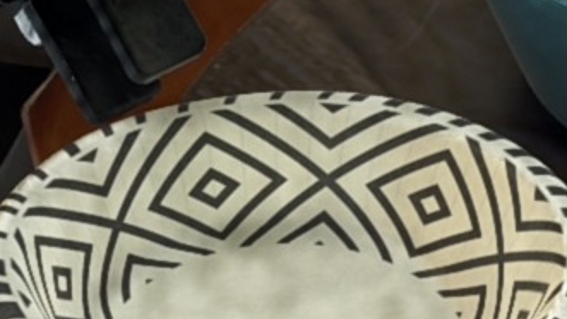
Camera-to-surface at <492, 285> range?
a) 746 millimetres
b) 203 millimetres
c) 314 millimetres
d) 484 millimetres
Answer: a
What distance separates the patterned bowl located at <226, 266> from the camera?
a) 1842 millimetres
b) 1191 millimetres
c) 2848 millimetres
d) 770 millimetres
Answer: d
Work out how far the surface at <95, 201> is from the camera's viewpoint.
a) 755 millimetres
b) 1478 millimetres
c) 386 millimetres
Answer: a
In this picture, how far from the camera is the surface at <353, 222>?
a) 1500 millimetres
b) 776 millimetres
Answer: b
Give the depth of the surface at <134, 0> relative to the camera.
a) 746 millimetres
b) 1540 millimetres
Answer: a
Estimate how far the surface at <95, 201> lies from the patterned bowl located at <226, 266> in the physical scene.
a) 40 millimetres
b) 74 millimetres
Answer: a
